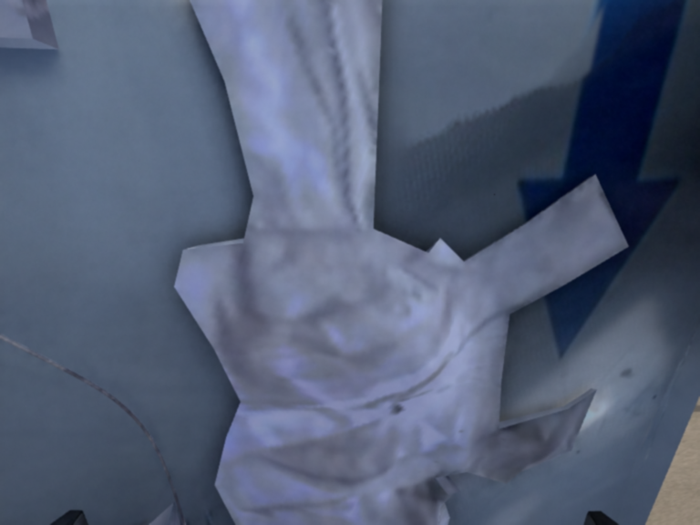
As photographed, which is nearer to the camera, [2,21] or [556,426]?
[2,21]

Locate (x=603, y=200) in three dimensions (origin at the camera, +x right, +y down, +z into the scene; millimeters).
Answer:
(91, -22, 119)

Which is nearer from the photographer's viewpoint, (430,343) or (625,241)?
(430,343)

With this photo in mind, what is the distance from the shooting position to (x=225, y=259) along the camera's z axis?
9.3 cm

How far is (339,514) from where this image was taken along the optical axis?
12.3 centimetres

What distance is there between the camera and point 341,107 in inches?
3.53

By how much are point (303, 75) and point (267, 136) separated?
18 millimetres

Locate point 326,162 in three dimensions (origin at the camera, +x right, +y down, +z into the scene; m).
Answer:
(-0.006, -0.028, 0.092)

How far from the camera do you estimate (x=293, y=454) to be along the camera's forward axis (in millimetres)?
117

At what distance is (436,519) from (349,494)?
44 millimetres

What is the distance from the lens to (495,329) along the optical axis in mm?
130

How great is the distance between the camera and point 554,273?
4.92 inches

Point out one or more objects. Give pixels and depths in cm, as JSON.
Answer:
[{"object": "white cloth", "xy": [373, 366], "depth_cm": 9.8}]

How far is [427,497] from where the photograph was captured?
136 mm

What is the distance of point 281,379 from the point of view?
10.2 cm

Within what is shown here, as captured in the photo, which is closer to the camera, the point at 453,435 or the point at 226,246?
the point at 226,246

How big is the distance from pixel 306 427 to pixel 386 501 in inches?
1.89

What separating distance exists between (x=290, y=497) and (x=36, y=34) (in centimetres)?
15.5
